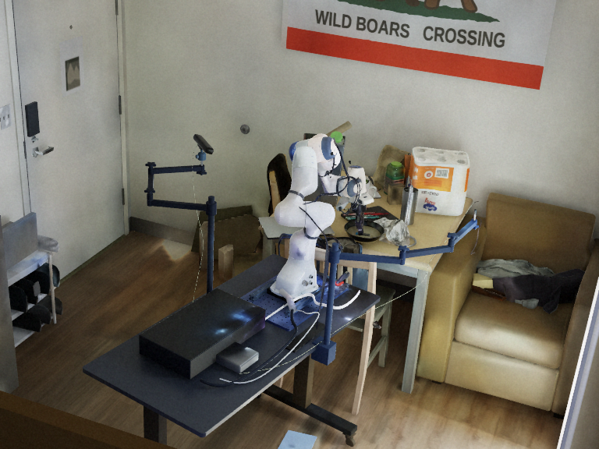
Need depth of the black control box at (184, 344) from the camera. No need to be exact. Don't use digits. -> Three hundred twenty-seven centimetres
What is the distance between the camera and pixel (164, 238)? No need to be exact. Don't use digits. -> Five hundred eighty-eight centimetres
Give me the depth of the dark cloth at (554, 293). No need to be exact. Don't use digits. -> Four hundred forty-five centimetres
